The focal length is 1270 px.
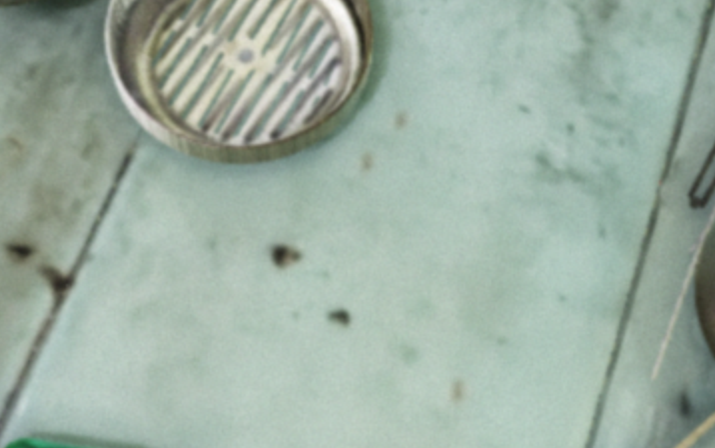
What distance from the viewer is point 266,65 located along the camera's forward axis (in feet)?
1.90

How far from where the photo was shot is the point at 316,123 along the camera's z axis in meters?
0.54

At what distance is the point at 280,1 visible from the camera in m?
0.59

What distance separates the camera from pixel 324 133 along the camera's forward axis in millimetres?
554

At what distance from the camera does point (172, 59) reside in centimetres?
57.8

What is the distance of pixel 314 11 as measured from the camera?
589 millimetres

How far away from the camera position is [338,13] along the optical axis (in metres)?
0.59

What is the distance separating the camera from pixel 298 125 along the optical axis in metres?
0.57

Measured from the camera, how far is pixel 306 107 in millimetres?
572
